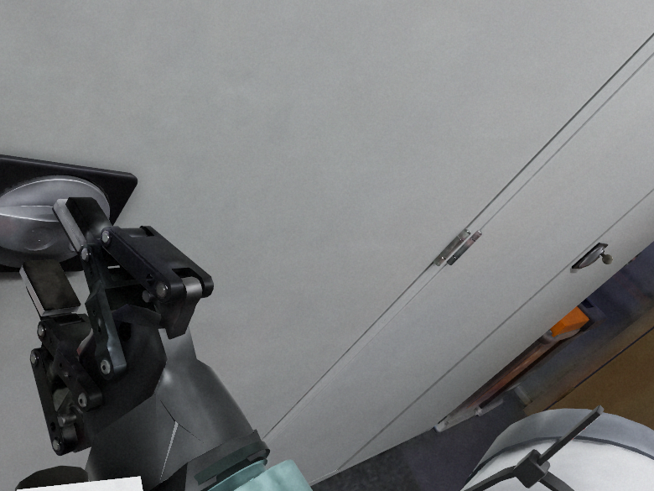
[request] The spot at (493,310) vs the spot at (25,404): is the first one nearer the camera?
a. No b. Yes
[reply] a
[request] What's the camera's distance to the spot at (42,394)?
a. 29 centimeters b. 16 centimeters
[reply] a
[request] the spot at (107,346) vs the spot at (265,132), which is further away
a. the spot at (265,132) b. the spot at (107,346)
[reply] a
